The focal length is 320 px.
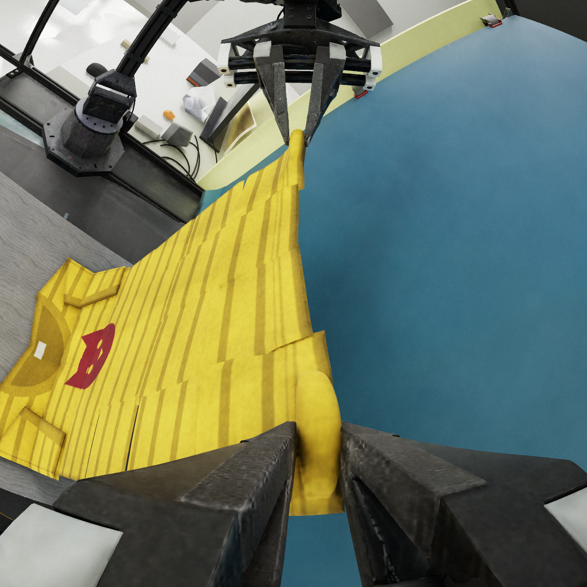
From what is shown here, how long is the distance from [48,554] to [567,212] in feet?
1.320

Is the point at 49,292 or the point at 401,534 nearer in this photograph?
the point at 401,534

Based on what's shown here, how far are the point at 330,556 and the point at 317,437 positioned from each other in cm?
28.2

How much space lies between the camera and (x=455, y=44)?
498 millimetres

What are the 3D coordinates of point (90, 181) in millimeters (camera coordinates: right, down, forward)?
(-461, -255, 589)

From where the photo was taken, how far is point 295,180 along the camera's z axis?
0.254 meters

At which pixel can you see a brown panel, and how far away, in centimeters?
(242,116), 123.4 centimeters

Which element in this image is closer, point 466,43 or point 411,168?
point 411,168

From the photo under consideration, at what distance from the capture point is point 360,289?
39.2 centimetres

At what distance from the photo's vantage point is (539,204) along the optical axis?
26.8 cm

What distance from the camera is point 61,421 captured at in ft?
0.896

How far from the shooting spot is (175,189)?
2.692ft

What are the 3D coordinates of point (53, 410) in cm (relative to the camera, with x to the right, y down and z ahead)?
(-29.1, 14.0, 29.0)

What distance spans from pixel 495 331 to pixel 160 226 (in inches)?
28.27

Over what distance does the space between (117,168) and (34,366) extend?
21.80 inches

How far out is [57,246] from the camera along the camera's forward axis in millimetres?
396

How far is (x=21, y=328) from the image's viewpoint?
1.028 ft

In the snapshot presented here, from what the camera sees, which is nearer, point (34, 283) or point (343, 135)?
point (34, 283)
